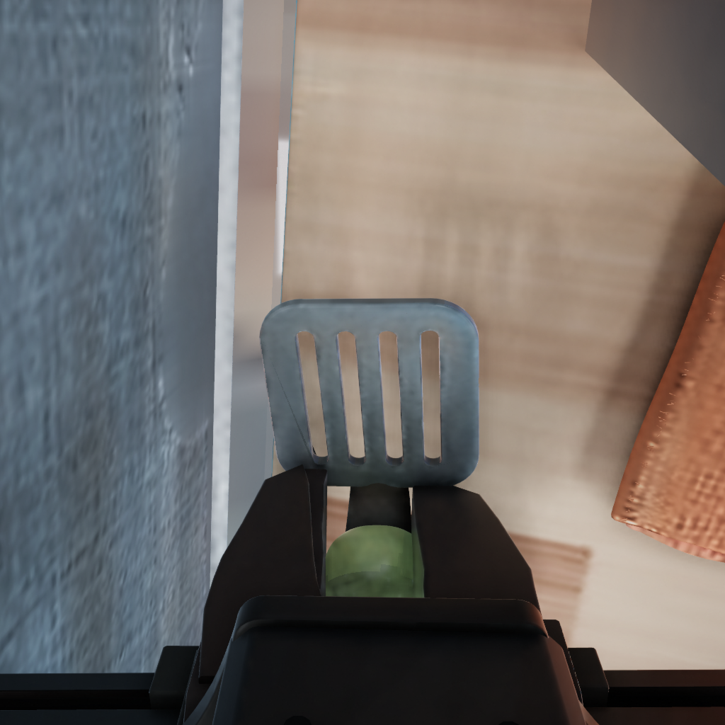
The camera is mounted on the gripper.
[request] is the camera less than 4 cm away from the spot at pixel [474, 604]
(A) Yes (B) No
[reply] (B) No
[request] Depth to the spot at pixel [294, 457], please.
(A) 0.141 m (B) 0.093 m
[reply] (A) 0.141 m
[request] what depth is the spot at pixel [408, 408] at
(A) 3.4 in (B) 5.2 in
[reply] (B) 5.2 in
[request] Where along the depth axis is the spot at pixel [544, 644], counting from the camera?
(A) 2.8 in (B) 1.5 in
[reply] (A) 2.8 in
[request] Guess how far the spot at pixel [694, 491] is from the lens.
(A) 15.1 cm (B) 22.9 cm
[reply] (A) 15.1 cm
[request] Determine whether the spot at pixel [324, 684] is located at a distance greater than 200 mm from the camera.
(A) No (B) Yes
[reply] (A) No
